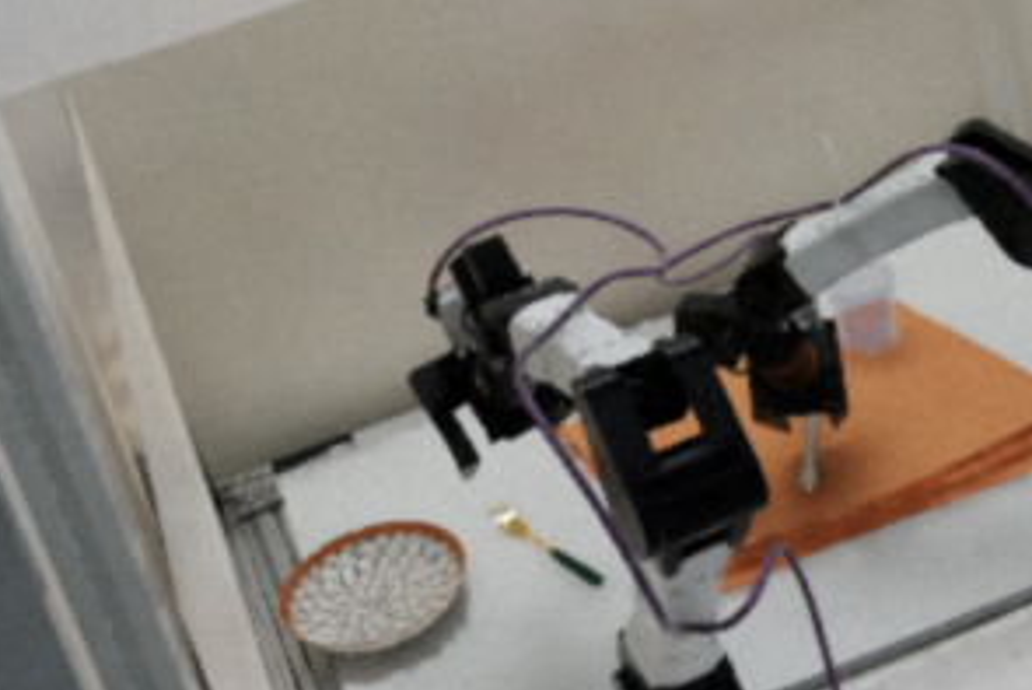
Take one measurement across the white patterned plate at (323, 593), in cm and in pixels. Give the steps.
Actual size ~ 20.3 cm
Edge pixels: (280, 618), (464, 556)
Size in the image = sqrt((464 - 280)**2 + (618 - 556)**2) = 194 px
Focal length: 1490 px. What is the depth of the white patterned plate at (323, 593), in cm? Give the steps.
Depth = focal length * actual size / size in the image = 1490 * 20.3 / 194 = 155.9 cm
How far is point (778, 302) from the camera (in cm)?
139.2
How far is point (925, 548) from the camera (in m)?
1.411
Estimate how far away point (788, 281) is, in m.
1.388
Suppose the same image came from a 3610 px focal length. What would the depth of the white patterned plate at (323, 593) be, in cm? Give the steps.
Depth = focal length * actual size / size in the image = 3610 * 20.3 / 194 = 377.7 cm
